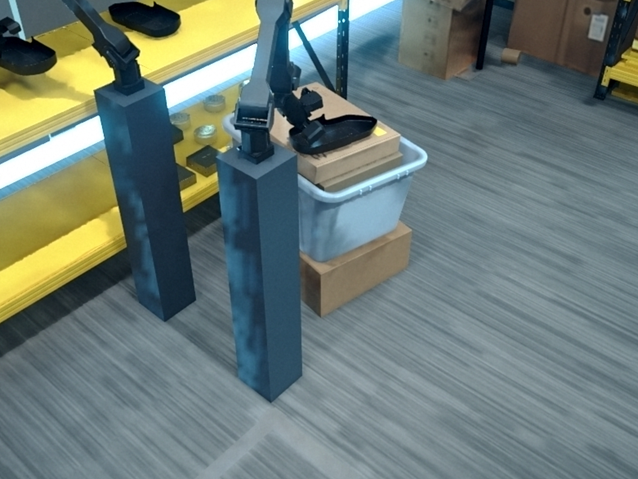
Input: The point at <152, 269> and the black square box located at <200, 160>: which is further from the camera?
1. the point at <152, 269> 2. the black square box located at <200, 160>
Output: 2. the black square box located at <200, 160>
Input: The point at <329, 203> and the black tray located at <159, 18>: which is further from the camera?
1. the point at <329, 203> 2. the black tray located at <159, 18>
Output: 2. the black tray located at <159, 18>
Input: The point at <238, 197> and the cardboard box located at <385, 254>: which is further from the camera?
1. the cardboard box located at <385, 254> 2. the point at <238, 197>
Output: 1. the cardboard box located at <385, 254>
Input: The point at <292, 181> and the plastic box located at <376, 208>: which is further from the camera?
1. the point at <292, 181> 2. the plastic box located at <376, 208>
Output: 2. the plastic box located at <376, 208>
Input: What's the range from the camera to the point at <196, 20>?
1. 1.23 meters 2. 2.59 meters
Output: 2. 2.59 meters
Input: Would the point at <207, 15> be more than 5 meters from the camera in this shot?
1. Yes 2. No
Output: 2. No
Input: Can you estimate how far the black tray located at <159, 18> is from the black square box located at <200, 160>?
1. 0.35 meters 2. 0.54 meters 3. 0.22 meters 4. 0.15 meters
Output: 2. 0.54 meters
